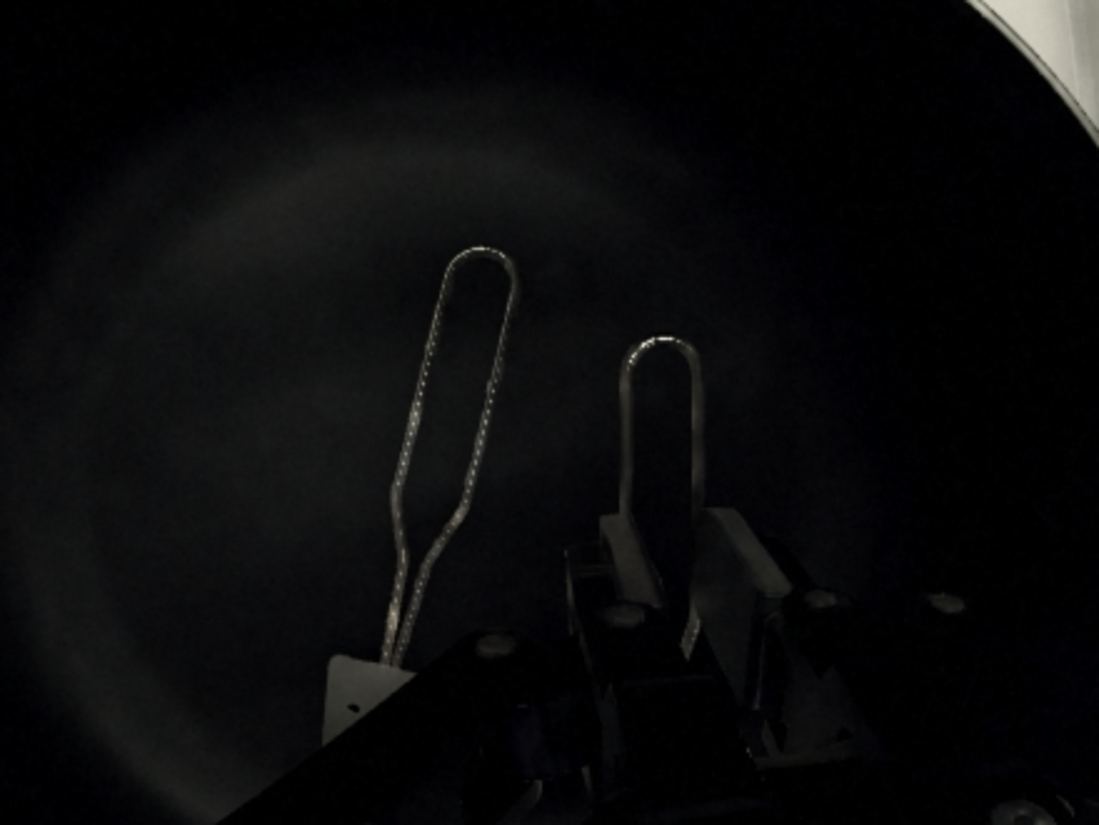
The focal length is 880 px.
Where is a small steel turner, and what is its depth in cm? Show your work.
Pixel: (380, 683)
Edges: (390, 490), (466, 512)
Span in pixels = √((466 - 390)² + (512 - 490)²) = 79 px
Physical span ≈ 1.8 cm
Depth = focal length × physical span / span in pixels = 880 × 1.8 / 79 = 20.1 cm
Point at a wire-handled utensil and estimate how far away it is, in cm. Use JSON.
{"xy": [623, 441], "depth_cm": 15.5}
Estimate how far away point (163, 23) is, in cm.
13.4
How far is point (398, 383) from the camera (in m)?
0.20
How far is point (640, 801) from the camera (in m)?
0.07
